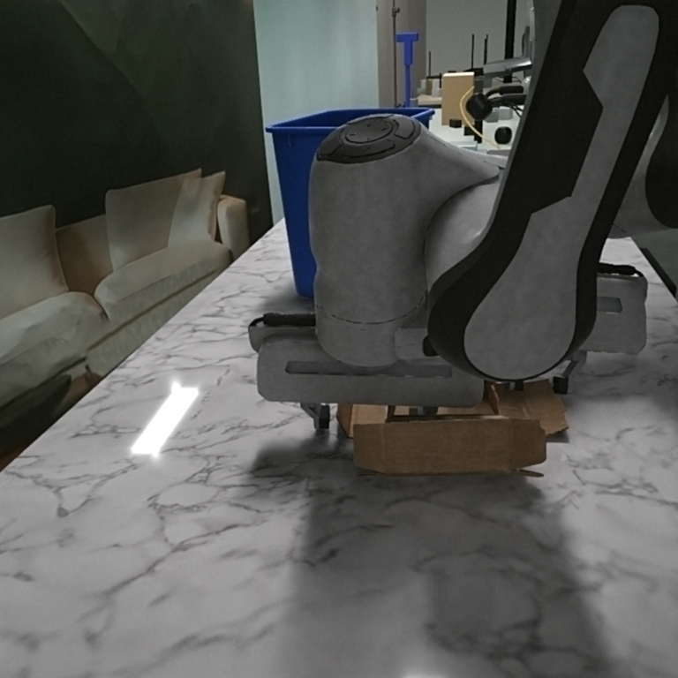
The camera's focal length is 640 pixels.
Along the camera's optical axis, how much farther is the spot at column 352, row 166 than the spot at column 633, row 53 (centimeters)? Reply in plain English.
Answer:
It's 10.9cm deeper.
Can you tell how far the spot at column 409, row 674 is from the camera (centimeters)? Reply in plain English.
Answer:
Depth: 38.0cm.
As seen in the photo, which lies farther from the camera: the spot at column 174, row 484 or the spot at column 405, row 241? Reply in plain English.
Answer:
The spot at column 174, row 484, I'd say.
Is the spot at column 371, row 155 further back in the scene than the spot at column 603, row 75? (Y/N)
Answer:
Y.
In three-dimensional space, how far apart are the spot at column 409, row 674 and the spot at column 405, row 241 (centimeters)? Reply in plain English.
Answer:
Best guess: 27.3cm.
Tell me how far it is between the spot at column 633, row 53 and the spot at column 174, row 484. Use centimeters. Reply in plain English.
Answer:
My estimate is 46.6cm.
